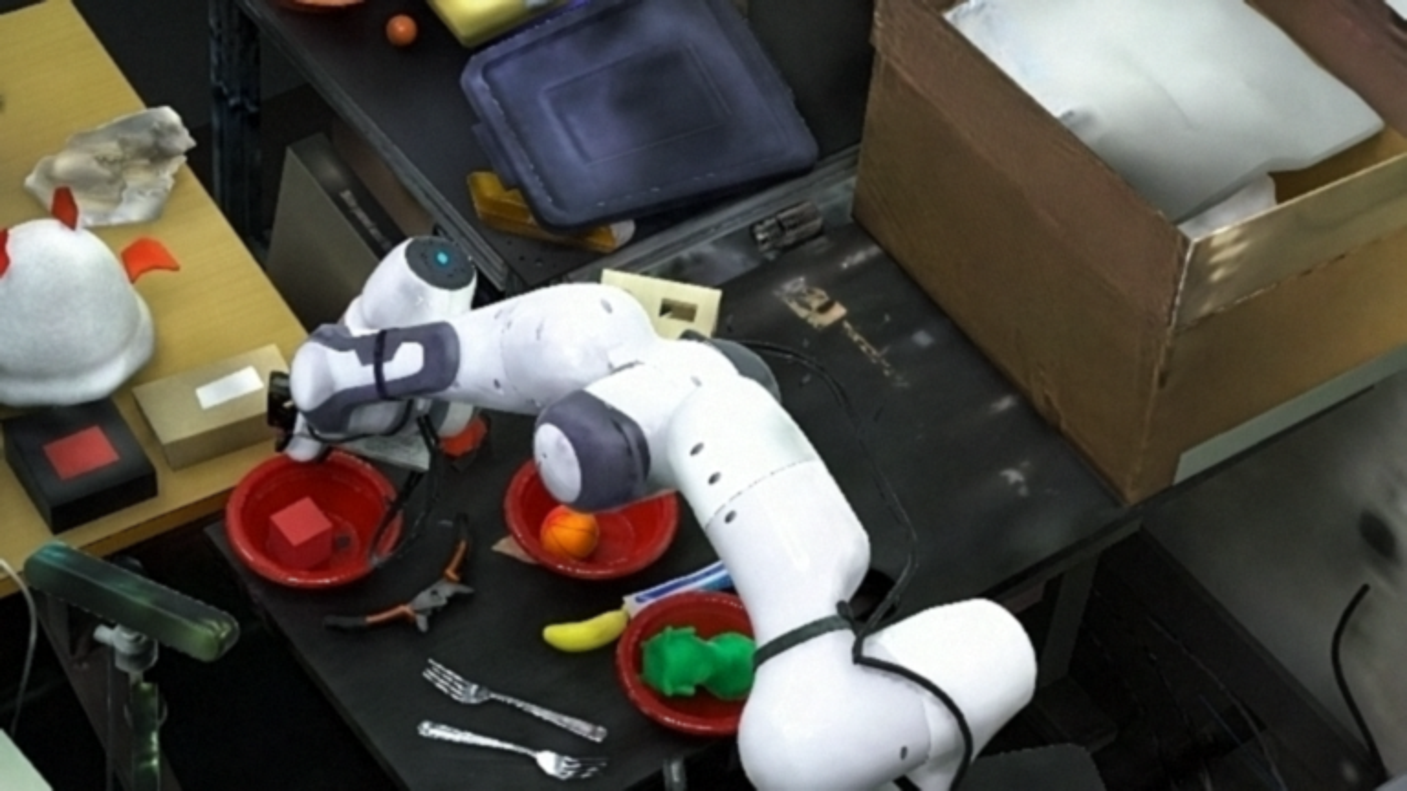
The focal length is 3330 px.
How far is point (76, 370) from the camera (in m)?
3.389
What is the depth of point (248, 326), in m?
3.555
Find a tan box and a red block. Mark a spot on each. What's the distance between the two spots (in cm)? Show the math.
Tan box: at (213, 412), depth ≈ 341.8 cm
Red block: at (292, 539), depth ≈ 333.8 cm
Gap across the image ≈ 15.5 cm
Depth gap = 341.8 - 333.8 = 8.0 cm
Distance = √(gap across the image² + depth gap²) = √(15.5² + 8.0²) = 17.4 cm
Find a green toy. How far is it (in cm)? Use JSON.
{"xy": [673, 660], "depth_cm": 323.2}
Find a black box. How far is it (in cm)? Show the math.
Location: (98, 458)
Edge pixels: (18, 481), (135, 436)
Size in the image = √((135 - 18)² + (481 - 436)²) = 125 px
True size ≈ 12.5 cm
Depth = focal length · true size / size in the image = 3330 · 12.5 / 125 = 333.0 cm
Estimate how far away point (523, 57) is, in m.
3.647
